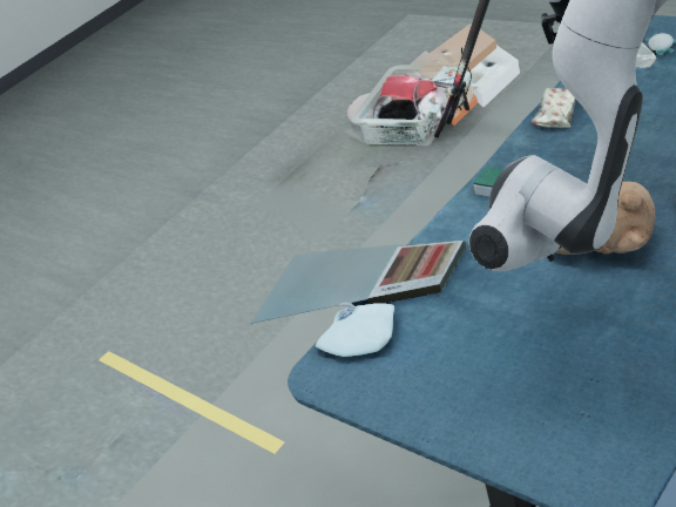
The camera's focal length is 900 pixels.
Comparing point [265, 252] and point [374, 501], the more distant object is point [265, 252].
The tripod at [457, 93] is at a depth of eleven feet.
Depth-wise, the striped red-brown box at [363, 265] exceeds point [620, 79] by two feet.
